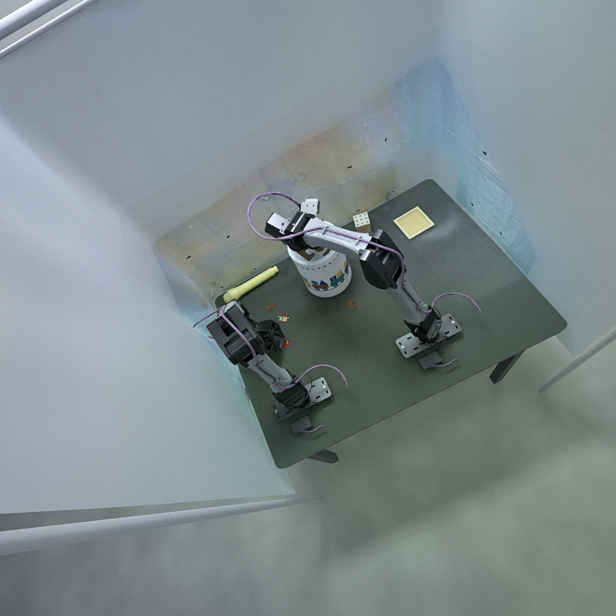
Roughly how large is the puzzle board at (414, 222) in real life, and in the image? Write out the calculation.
Actual span ≈ 11.0 cm
Edge pixels: (401, 230), (426, 215)
Span in the image = √((426 − 401)² + (230 − 215)²) = 29 px
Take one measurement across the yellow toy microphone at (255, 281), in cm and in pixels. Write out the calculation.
Actual span ≈ 24.5 cm
Edge pixels: (223, 299), (278, 270)
Span in the image = √((278 − 223)² + (299 − 270)²) = 62 px
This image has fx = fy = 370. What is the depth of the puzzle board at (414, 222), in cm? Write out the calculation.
Distance from the camera = focal length × actual span ÷ span in the image = 370 × 11.0 ÷ 29 = 140.3 cm
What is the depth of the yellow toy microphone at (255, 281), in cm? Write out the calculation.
Distance from the camera = focal length × actual span ÷ span in the image = 370 × 24.5 ÷ 62 = 146.2 cm
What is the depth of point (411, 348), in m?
1.173
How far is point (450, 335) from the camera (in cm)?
115.7
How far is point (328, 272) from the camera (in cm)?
124.6
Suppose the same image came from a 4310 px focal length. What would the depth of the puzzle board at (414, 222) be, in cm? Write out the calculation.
Distance from the camera = focal length × actual span ÷ span in the image = 4310 × 11.0 ÷ 29 = 1634.8 cm
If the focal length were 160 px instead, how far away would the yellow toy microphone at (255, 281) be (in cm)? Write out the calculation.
Distance from the camera = focal length × actual span ÷ span in the image = 160 × 24.5 ÷ 62 = 63.2 cm
